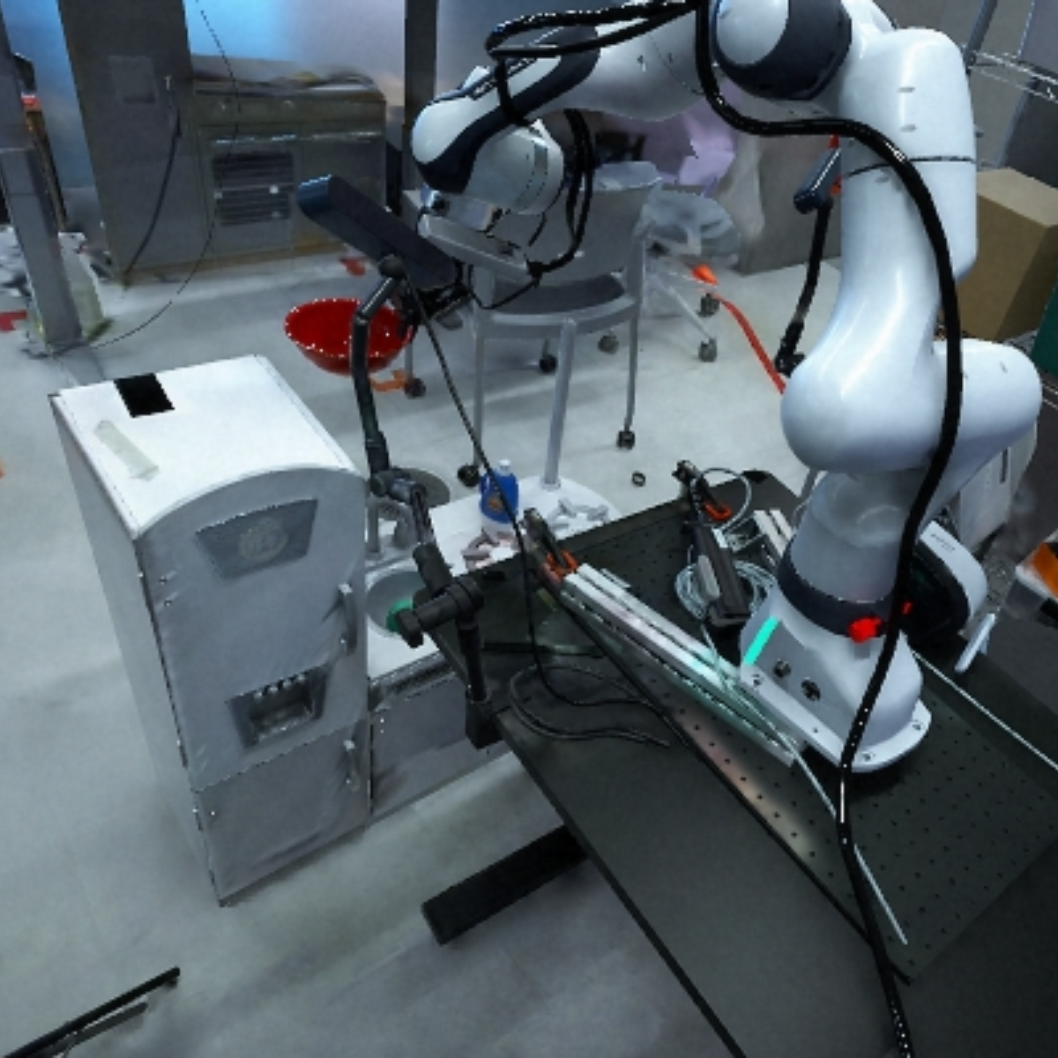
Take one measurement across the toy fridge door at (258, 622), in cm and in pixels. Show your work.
Real span ≈ 25.0 cm
Endpoints: (161, 644), (367, 599)
Apparent span = sqrt((367 - 161)^2 + (644 - 599)^2) = 211 px
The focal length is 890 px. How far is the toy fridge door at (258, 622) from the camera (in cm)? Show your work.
Distance = focal length * real span / apparent span = 890 * 25.0 / 211 = 105.5 cm
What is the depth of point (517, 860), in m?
1.516
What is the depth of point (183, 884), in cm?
145.3
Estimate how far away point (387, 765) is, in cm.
148.5
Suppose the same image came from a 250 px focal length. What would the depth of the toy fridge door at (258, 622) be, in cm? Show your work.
Distance = focal length * real span / apparent span = 250 * 25.0 / 211 = 29.6 cm
